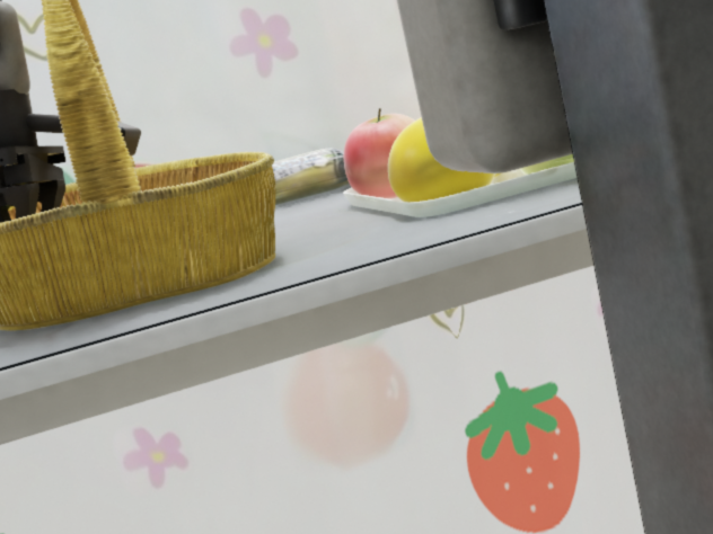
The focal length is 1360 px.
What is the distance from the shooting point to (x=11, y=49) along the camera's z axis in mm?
1032

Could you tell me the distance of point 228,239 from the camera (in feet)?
3.316

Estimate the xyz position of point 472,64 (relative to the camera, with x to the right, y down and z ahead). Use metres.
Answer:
(0.064, -0.112, 0.757)

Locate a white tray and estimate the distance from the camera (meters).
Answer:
[515, 183], 1.125 meters

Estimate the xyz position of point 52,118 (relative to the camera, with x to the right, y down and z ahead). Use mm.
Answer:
(-234, -114, 1052)

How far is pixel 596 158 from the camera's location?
0.710 meters

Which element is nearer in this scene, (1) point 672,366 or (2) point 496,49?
(1) point 672,366

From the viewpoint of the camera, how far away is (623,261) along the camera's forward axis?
71.2cm

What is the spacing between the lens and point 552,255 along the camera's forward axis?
1.073 meters

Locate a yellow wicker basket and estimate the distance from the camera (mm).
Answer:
(221,229), 1004 mm

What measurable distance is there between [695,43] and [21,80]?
0.585 m

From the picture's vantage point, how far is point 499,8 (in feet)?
2.451

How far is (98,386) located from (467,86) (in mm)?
365

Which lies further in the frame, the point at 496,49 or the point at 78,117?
the point at 78,117

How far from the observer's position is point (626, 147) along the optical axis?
2.226 ft

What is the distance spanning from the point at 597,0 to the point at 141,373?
0.454 metres

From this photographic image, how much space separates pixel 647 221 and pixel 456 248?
318mm

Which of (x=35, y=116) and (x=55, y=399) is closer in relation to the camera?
(x=55, y=399)

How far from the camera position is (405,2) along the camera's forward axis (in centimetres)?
80.1
